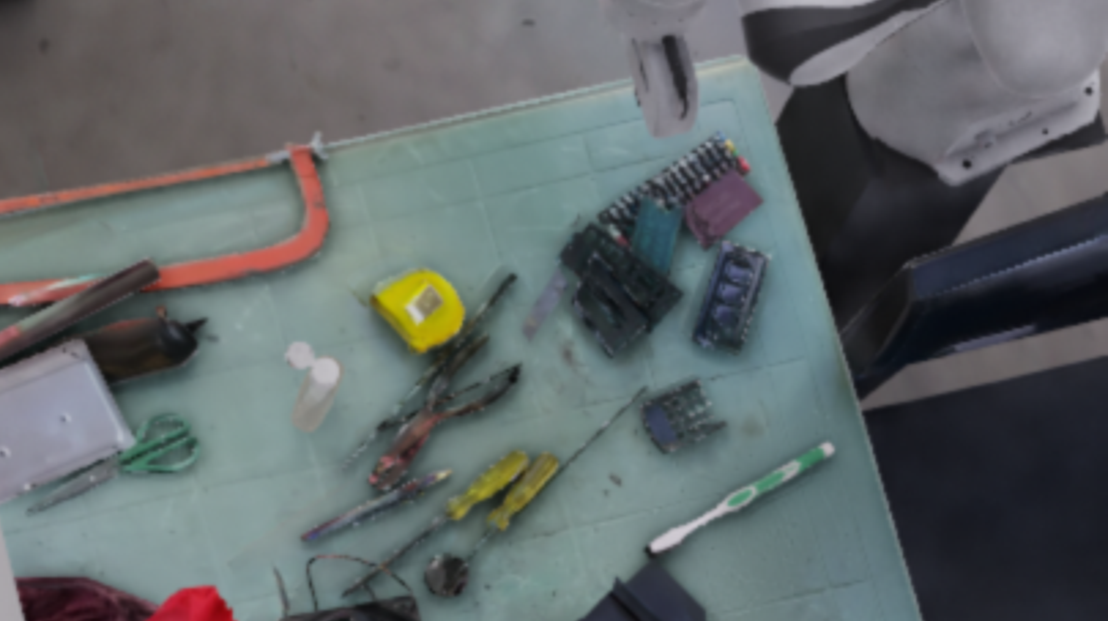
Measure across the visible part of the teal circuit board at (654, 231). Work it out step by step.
True size ~ 5.3 cm
Endpoints: (647, 265), (661, 205)
Size in the image = sqrt((661 - 647)**2 + (265 - 205)**2) = 62 px
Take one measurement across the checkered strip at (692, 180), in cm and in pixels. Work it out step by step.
True size ~ 13.6 cm
Endpoints: (613, 235), (736, 150)
Size in the image = sqrt((736 - 613)**2 + (235 - 150)**2) = 150 px
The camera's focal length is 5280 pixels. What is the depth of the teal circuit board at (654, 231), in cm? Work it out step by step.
Distance from the camera = focal length * true size / size in the image = 5280 * 5.3 / 62 = 451.4 cm
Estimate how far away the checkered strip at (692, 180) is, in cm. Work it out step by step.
Distance from the camera = focal length * true size / size in the image = 5280 * 13.6 / 150 = 478.7 cm
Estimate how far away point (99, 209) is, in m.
4.503
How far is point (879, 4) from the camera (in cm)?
402.7
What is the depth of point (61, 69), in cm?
531.2
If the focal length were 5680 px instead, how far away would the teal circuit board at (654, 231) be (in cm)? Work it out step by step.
Distance from the camera = focal length * true size / size in the image = 5680 * 5.3 / 62 = 485.5 cm
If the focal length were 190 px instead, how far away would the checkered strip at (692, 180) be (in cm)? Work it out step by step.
Distance from the camera = focal length * true size / size in the image = 190 * 13.6 / 150 = 17.2 cm
